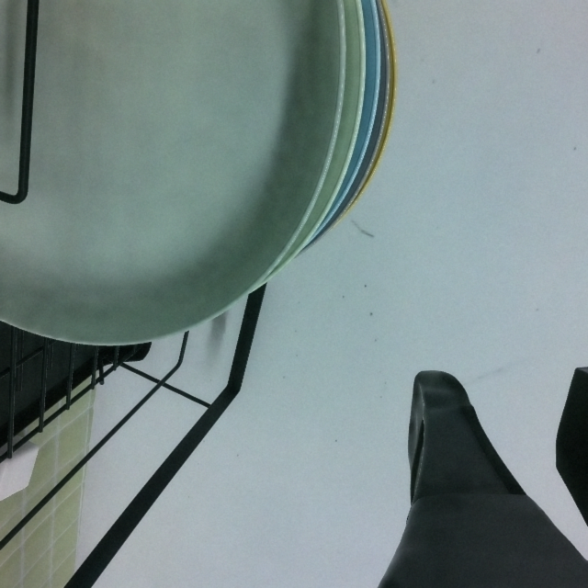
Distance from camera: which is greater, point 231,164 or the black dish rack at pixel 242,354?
the black dish rack at pixel 242,354
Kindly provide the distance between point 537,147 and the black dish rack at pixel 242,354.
10.5 inches
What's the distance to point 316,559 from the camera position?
23.2 inches
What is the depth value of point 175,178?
7.5 inches
